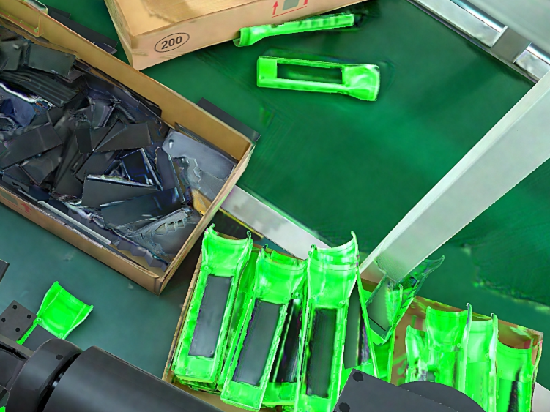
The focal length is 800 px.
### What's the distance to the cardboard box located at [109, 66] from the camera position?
~0.979 meters.

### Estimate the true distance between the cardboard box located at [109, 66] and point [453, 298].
~0.524 meters.

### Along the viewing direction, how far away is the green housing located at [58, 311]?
~0.918 meters.

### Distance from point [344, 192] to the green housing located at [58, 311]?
~0.394 meters.

